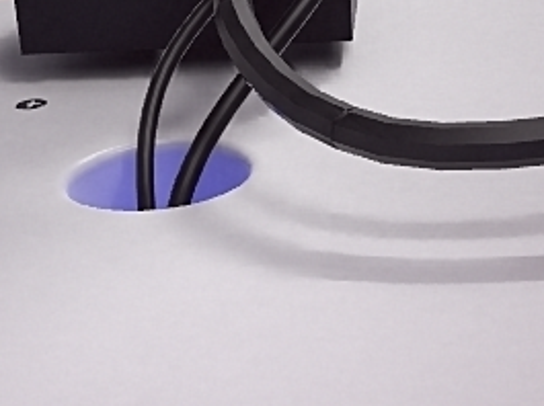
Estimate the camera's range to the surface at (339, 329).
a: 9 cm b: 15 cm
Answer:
b
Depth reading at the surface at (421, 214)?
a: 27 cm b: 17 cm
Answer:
b
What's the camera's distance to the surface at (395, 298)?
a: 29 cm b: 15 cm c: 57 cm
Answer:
b
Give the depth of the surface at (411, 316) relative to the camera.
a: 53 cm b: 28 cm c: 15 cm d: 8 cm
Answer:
c
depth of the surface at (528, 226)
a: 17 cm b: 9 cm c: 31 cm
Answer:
a
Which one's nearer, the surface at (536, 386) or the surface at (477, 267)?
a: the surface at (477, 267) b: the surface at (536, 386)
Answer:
b
